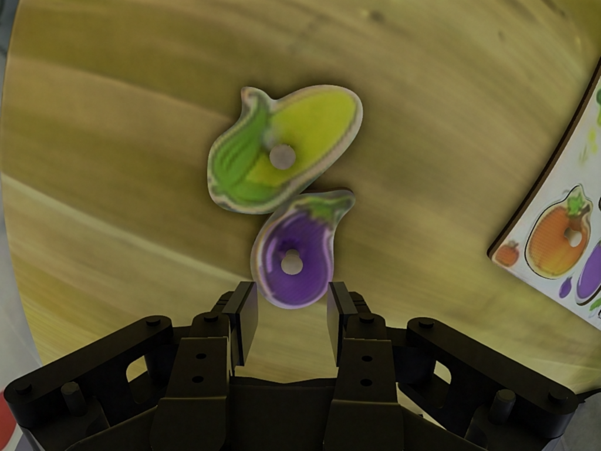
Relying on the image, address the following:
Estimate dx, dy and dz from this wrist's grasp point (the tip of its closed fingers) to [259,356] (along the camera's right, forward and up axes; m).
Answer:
(-0.026, 0.076, -0.059)

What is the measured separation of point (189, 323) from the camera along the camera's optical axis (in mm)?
194

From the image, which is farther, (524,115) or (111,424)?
(524,115)

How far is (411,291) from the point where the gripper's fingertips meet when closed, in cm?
8.5

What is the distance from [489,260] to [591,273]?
0.122 m

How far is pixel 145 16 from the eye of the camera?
0.347 ft

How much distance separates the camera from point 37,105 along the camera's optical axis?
4.78 inches

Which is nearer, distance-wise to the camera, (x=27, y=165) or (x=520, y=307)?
(x=27, y=165)

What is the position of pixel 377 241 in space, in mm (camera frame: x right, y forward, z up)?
(41, 161, -8)

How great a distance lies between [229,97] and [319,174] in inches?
2.11

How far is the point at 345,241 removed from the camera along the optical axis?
0.161 metres

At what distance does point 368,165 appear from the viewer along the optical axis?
0.141 meters

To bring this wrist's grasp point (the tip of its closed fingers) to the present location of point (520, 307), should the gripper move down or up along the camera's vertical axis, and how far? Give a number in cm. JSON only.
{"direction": "down", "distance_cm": 2.7}

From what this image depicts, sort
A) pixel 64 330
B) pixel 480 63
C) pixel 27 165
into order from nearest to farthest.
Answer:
pixel 480 63, pixel 27 165, pixel 64 330

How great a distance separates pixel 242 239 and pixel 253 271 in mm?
19

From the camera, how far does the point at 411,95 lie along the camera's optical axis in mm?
124

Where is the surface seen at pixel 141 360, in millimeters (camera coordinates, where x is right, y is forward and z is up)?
(-134, 220, -114)

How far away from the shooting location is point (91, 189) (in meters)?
0.147

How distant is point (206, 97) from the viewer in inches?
4.97

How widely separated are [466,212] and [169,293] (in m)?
0.183

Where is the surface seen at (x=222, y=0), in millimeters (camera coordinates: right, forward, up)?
(-34, 105, 96)

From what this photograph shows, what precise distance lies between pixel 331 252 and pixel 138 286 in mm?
126

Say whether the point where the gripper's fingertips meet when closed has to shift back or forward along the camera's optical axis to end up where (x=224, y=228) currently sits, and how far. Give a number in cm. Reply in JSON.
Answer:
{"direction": "forward", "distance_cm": 2.5}

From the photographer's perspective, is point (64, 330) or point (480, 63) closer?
point (480, 63)

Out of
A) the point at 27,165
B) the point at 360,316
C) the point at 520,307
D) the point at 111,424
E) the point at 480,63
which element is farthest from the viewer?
the point at 520,307

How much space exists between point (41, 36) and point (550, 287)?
362 mm

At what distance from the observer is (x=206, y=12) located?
0.352 feet
